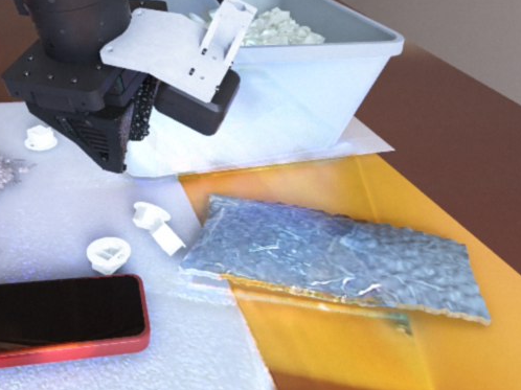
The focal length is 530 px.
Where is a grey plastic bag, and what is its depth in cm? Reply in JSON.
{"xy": [286, 245], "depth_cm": 41.4}
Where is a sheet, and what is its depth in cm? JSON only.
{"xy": [360, 142], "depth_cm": 62.6}
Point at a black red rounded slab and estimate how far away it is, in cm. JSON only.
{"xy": [30, 313], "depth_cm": 34.6}
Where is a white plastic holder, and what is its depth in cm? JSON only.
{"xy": [149, 214], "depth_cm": 44.2}
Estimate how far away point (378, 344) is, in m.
0.371
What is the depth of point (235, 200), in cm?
48.9
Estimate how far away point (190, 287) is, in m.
0.402
